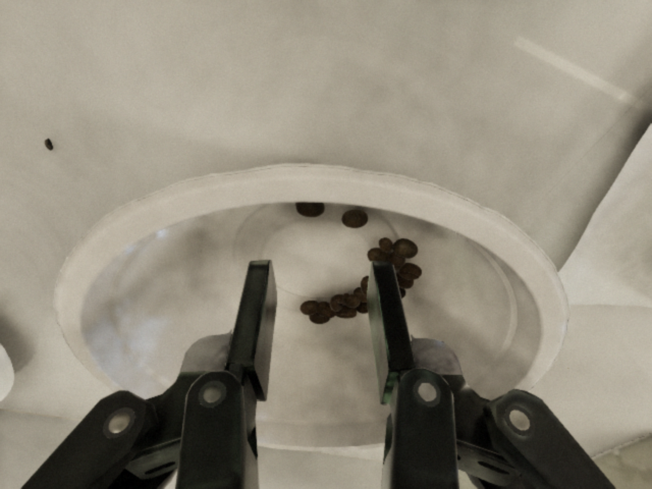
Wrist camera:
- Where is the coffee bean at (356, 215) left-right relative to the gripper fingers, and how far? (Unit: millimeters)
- Right: 13 mm.
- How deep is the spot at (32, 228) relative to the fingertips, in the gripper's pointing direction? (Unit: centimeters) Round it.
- 3 cm.
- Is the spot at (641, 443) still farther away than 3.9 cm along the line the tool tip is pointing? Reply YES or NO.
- NO.
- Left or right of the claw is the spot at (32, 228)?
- Left.
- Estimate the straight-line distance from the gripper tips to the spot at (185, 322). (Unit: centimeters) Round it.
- 7 cm.
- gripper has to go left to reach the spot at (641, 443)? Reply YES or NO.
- NO.
